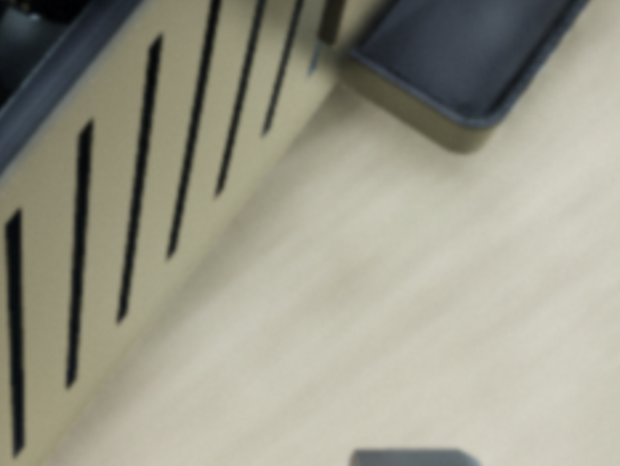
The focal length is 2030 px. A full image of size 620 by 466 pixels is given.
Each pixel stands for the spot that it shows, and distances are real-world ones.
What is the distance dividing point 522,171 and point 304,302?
3.6 centimetres

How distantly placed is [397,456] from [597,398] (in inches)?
6.63

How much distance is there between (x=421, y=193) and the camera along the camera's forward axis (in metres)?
0.27

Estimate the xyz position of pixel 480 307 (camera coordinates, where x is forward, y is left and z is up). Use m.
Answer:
(0.269, -0.022, -0.010)

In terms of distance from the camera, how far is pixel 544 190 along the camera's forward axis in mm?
277

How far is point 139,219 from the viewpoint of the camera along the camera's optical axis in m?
0.21

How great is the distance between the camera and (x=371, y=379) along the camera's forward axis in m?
0.26

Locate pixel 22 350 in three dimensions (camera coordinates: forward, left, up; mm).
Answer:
(197, 28, -11)

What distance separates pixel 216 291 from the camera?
266 mm

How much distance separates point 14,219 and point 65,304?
1.45 inches

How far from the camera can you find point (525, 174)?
0.909 ft

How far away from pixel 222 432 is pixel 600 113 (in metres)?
0.07

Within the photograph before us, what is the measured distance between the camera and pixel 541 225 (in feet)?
0.90

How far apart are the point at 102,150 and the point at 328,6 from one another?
0.03m

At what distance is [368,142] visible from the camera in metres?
0.28

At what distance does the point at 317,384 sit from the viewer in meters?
0.26

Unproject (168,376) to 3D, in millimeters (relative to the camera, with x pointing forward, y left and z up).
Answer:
(261, 18, -18)
